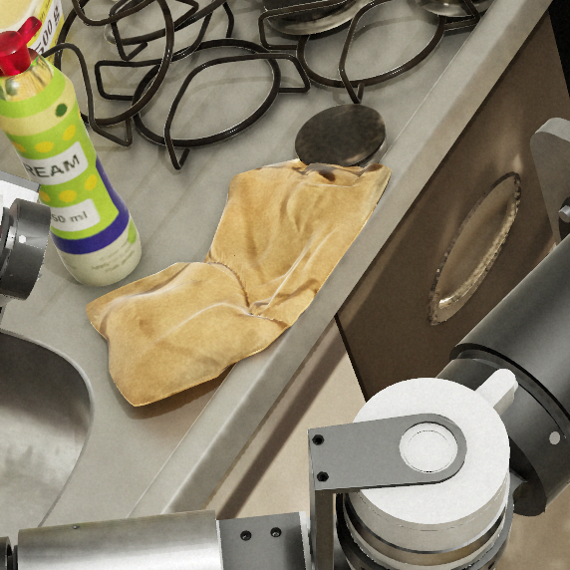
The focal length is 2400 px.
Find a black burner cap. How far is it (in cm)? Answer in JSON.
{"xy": [343, 140], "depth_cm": 199.2}
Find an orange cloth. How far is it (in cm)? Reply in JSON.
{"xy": [284, 216], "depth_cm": 195.1}
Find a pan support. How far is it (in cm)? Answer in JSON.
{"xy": [168, 142], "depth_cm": 202.1}
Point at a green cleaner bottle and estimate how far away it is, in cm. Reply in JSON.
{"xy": [29, 116], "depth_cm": 183.9}
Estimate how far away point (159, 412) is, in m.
1.862
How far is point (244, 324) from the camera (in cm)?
185.9
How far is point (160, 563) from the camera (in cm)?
150.2
